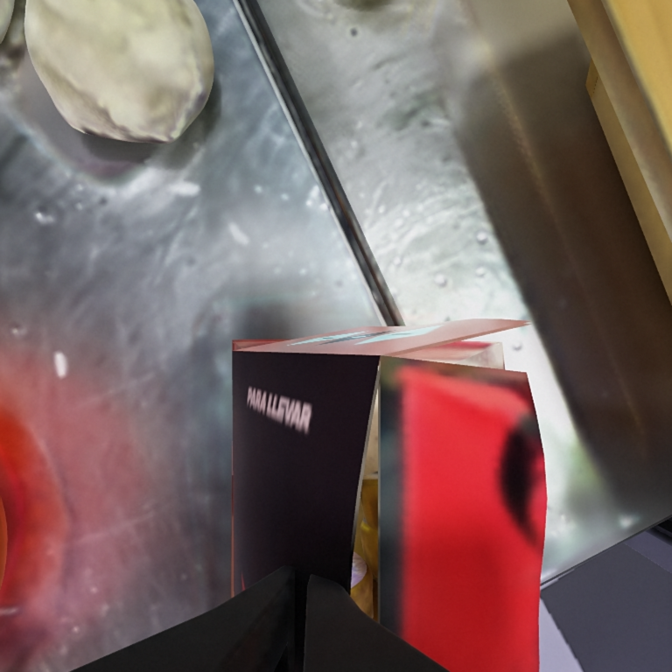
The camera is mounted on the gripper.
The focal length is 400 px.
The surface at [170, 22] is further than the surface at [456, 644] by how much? ~72 millimeters
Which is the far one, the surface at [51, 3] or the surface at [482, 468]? the surface at [51, 3]
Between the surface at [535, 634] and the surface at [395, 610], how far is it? ~32 millimeters
